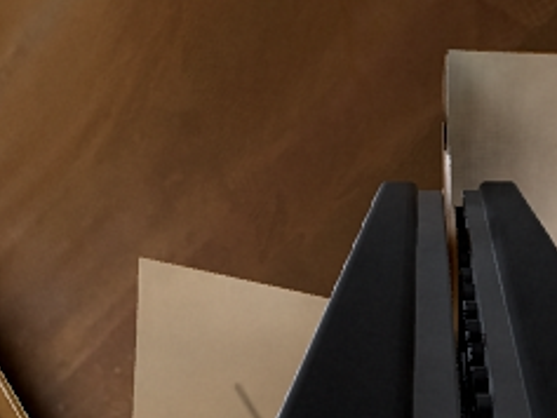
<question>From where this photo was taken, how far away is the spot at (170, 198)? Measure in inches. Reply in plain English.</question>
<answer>Close to 8 inches.</answer>
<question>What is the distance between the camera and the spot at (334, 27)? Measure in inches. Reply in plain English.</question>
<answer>It's roughly 7 inches from the lens.</answer>
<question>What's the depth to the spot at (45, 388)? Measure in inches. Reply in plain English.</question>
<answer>Looks like 9 inches.</answer>
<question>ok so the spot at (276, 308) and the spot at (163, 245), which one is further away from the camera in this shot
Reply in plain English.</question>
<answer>the spot at (163, 245)</answer>
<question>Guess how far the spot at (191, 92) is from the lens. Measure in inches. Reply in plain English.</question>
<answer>About 8 inches from the camera.</answer>
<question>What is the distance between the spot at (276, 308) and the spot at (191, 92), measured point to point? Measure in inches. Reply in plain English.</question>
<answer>3 inches or so.</answer>
